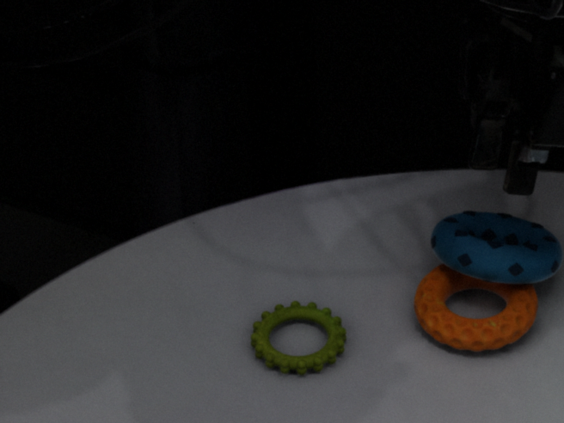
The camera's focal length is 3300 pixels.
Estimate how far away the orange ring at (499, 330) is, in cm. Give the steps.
Actual size ≈ 8.7 cm
Opposite edges: (414, 298), (532, 324)
Size in pixels = √((532 − 414)² + (324 − 298)²) = 121 px
Depth = focal length × actual size / size in pixels = 3300 × 8.7 / 121 = 237.3 cm
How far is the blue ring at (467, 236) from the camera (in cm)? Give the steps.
Actual size ≈ 9.6 cm
Opposite edges: (430, 242), (563, 253)
Size in pixels = √((563 − 430)² + (253 − 242)²) = 133 px
Depth = focal length × actual size / size in pixels = 3300 × 9.6 / 133 = 238.2 cm
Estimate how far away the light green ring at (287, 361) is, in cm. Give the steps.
Actual size ≈ 6.7 cm
Opposite edges: (251, 335), (345, 340)
Size in pixels = √((345 − 251)² + (340 − 335)²) = 94 px
Depth = focal length × actual size / size in pixels = 3300 × 6.7 / 94 = 235.2 cm
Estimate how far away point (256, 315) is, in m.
2.38
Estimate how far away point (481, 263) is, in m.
2.35
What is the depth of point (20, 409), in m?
2.31
